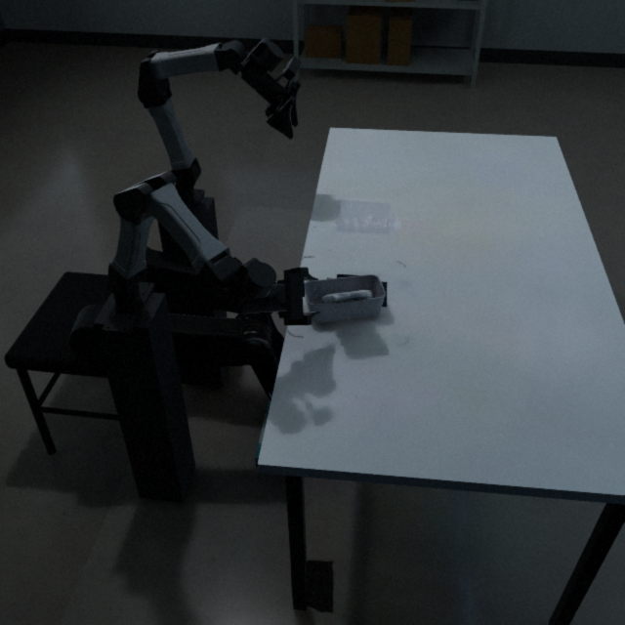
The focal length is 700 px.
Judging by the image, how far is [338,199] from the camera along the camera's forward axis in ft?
6.839

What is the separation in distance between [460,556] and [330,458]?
2.915ft

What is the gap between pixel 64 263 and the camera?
316.1 centimetres

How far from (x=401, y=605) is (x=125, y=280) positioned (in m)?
1.130

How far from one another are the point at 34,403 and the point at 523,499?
1.533 metres

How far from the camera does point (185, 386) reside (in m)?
2.548

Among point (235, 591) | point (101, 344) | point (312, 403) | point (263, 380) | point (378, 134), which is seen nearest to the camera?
point (312, 403)

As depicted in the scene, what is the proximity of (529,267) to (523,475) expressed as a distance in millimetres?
684

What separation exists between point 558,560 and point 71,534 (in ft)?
4.639

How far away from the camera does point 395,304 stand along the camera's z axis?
169.4 centimetres

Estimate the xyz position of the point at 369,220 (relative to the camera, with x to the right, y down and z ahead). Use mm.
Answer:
(163, -263, 1994)

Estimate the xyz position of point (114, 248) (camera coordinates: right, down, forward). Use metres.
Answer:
(-0.917, -0.297, 3.250)

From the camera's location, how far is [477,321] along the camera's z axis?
5.382 ft

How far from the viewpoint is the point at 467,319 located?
1.646m

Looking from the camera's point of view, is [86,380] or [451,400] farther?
[86,380]

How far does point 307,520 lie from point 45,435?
0.882m

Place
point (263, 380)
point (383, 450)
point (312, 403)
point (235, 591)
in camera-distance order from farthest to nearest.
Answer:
point (263, 380)
point (235, 591)
point (312, 403)
point (383, 450)

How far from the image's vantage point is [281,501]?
2.157 metres

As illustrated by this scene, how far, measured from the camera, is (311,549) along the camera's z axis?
6.654 feet

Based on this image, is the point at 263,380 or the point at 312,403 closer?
the point at 312,403

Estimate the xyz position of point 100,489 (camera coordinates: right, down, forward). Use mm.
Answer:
(-666, 555, 2196)

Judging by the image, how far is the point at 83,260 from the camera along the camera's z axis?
3.178m

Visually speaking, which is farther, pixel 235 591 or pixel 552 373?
pixel 235 591
